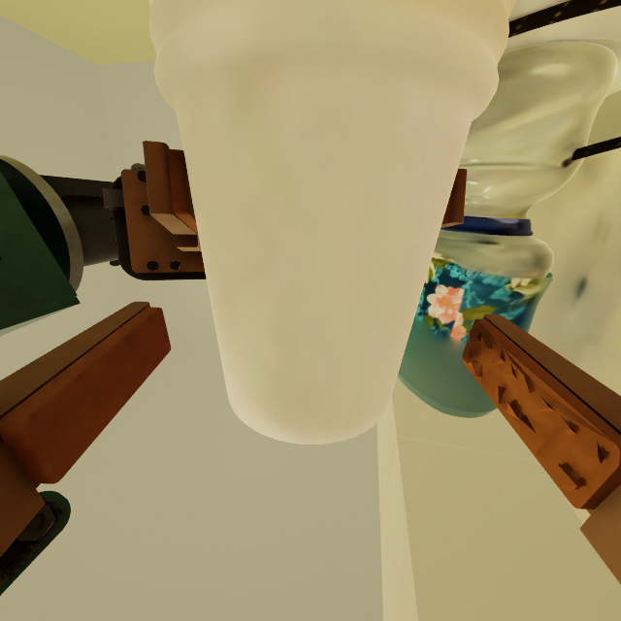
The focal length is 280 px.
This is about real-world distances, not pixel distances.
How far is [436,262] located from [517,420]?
1.797 ft

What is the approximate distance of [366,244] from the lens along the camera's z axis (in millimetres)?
47

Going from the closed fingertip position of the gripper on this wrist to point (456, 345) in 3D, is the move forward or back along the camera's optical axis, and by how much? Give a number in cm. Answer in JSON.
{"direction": "forward", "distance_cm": 48.9}

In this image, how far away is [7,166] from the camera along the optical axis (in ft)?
0.888

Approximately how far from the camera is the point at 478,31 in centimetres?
3.9

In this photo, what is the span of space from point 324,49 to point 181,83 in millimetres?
26

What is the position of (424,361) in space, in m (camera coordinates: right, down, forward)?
(0.249, 0.111, 0.606)

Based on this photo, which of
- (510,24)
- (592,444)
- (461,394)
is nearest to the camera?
(592,444)

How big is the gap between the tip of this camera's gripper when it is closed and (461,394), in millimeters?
631

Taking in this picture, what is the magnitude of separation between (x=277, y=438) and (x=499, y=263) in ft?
1.804

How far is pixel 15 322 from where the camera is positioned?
0.227m

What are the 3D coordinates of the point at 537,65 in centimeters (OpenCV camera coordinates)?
(32.2, -34.8, 39.4)

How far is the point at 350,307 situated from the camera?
0.051 metres

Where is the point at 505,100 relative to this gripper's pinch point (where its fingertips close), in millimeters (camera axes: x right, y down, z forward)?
(298, -329, 359)

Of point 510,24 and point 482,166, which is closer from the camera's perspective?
point 510,24

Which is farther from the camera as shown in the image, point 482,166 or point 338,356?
point 482,166

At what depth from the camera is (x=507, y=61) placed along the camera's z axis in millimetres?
410

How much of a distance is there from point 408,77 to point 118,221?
0.121 meters

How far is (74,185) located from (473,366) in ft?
1.473

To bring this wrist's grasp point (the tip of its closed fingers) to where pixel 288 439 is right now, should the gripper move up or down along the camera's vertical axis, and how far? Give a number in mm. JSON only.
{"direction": "down", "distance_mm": 24}

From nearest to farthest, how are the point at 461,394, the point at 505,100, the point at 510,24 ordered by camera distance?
the point at 510,24
the point at 505,100
the point at 461,394

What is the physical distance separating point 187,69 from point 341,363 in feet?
0.181

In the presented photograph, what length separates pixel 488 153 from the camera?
0.453 m

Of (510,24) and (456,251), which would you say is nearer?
(510,24)

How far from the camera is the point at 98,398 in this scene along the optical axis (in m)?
0.047

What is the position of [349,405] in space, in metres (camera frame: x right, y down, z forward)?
(0.009, 0.021, 0.062)

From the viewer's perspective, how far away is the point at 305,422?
0.062 meters
